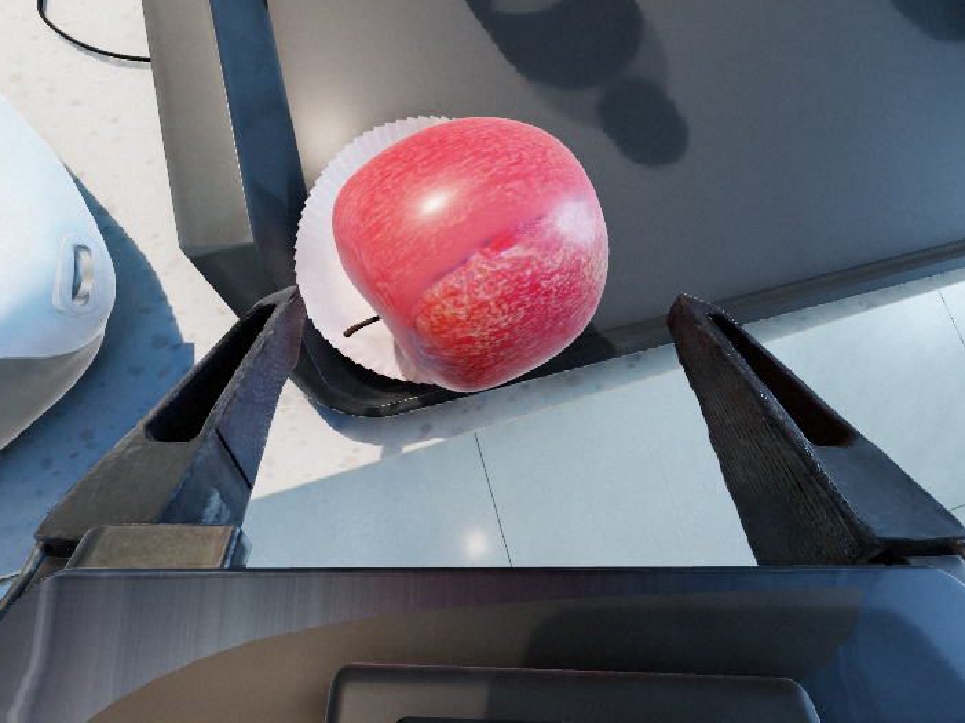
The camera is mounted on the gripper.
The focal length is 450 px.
The thin black wire: still ahead of the fingertips after they advance 0.06 m in the direction they face?
a) Yes
b) No
a
To get my fingers lined up with the thin black wire, which way and how far do I move sideways?
a) left by 0.16 m
b) right by 0.16 m
a
Check: point 741,29 lies to the left of the end effector?
a) No
b) Yes
a
